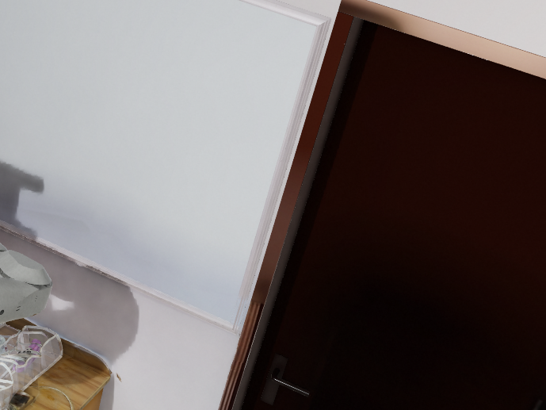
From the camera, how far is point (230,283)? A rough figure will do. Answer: 1.9 m.
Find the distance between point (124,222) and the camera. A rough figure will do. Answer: Somewhere near 2.0 m.
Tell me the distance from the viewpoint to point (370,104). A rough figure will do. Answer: I'd say 1.8 m.
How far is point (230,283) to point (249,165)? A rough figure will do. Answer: Estimated: 0.3 m.
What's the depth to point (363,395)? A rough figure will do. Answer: Looks like 2.1 m.
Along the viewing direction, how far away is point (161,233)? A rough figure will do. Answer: The camera is 2.0 m from point (161,233).
